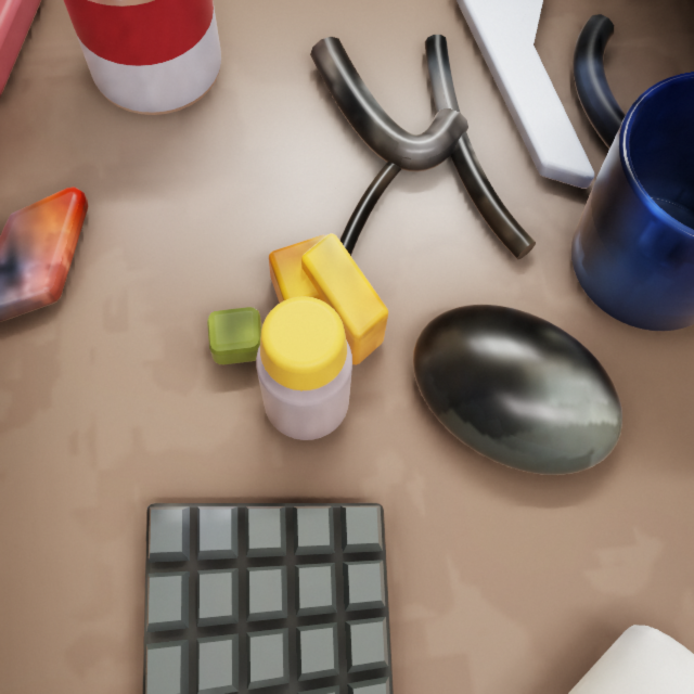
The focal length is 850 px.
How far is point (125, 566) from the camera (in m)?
0.350
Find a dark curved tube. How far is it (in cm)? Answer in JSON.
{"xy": [349, 82], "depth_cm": 42.6}
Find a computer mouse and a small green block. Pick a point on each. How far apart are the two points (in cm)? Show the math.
Computer mouse: at (516, 369), depth ≈ 34.9 cm
Small green block: at (244, 333), depth ≈ 37.1 cm
Offset across the image ≈ 11.6 cm
Depth offset = 37.1 − 34.9 = 2.2 cm
Total distance = √(offset across the image² + depth offset²) = √(11.6² + 2.2²) = 11.8 cm
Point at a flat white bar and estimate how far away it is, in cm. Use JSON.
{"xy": [555, 143], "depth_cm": 42.1}
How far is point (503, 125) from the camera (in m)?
0.441
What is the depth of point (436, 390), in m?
0.361
